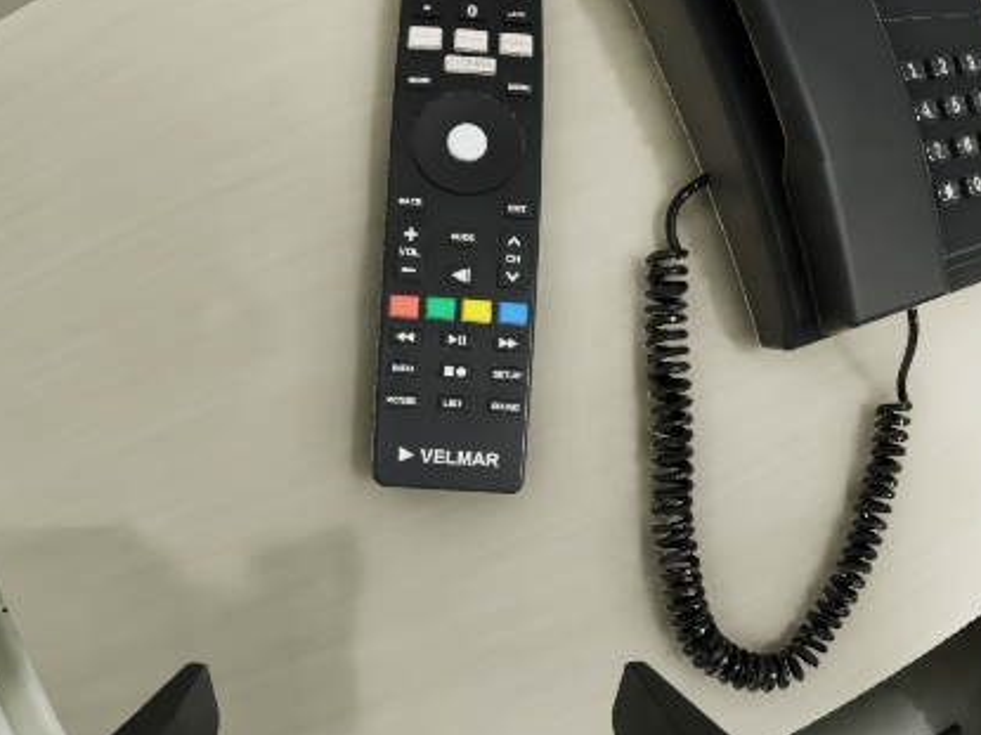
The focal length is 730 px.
Q: My camera shows the black tv remote at (478, 346); should I move up or down in this frame to point straight at it?
A: That's a move up.
Q: What is the projected distance from the fingertips to the black tv remote at (478, 346) along the approach direction?
A: Approx. 117 millimeters.
Q: In the left-right direction, how far is the black tv remote at (478, 346) from the fingers?
A: Around 20 millimeters right.
